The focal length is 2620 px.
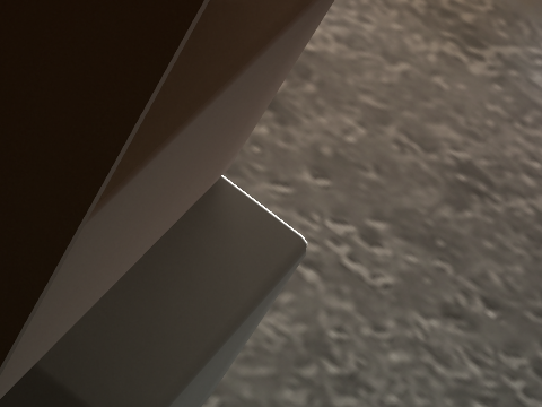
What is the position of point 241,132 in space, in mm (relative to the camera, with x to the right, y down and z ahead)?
(-6, -15, 545)

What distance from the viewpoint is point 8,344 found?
1.217 ft

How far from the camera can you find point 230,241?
0.557 m

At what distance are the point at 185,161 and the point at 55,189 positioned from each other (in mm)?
147

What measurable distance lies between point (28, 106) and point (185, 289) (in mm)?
194

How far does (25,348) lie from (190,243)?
0.080 m

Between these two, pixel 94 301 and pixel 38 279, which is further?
pixel 94 301

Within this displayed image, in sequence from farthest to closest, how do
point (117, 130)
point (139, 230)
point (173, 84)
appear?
point (139, 230), point (173, 84), point (117, 130)

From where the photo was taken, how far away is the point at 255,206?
568mm

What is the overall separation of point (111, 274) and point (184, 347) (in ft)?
0.084

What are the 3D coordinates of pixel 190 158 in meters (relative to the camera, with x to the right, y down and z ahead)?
(-0.016, -0.009, 0.503)

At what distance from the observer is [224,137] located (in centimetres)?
52.6

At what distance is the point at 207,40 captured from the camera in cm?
48.9

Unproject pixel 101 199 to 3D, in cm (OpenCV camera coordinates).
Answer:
(-2.9, -0.1, 44.7)

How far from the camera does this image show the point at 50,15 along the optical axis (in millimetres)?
341

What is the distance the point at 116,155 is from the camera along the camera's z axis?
0.346 metres

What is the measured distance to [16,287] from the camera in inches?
14.38

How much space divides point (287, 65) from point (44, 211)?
18.7 centimetres

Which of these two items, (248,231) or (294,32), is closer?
(294,32)

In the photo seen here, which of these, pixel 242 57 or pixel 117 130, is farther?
pixel 242 57

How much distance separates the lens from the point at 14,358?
0.473 meters

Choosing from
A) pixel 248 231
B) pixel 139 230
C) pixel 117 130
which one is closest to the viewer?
pixel 117 130

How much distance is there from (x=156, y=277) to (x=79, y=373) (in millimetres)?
36
